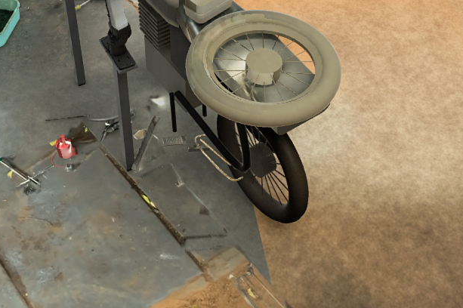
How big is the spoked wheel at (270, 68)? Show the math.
Actual span ≈ 56.9 cm
Endpoints: (185, 68), (341, 68)
Apparent span = 341 − 185 = 156 px
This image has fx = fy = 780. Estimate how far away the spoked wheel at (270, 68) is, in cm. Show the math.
Distance from the camera = focal length × actual span / apparent span = 780 × 56.9 / 156 = 284.5 cm
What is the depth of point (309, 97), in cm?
274.7
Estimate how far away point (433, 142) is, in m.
3.880
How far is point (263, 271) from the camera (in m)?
3.341
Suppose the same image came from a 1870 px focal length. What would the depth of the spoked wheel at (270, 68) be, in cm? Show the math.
Distance from the camera = focal length × actual span / apparent span = 1870 × 56.9 / 156 = 682.1 cm
